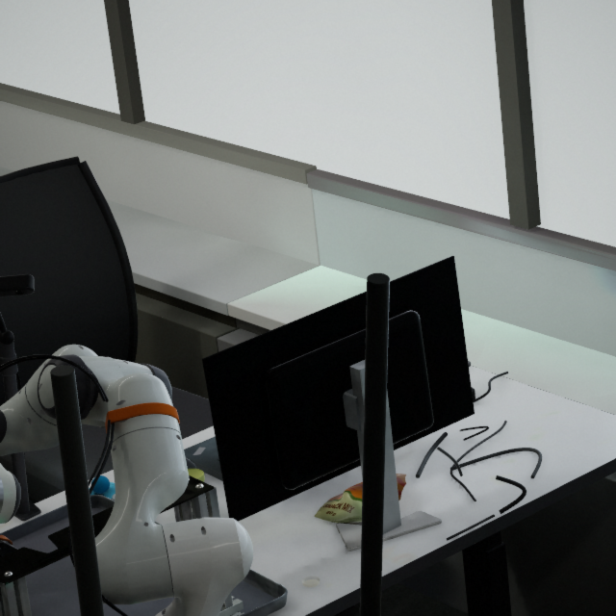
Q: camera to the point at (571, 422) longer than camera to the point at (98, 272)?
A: no
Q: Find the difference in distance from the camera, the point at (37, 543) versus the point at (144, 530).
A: By about 0.97 m.
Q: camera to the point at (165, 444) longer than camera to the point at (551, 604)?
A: no
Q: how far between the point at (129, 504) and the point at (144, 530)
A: That's roughly 0.05 m.
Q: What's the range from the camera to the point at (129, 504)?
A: Close to 3.59 m.
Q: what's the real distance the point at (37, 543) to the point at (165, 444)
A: Roughly 0.98 m in a straight line.
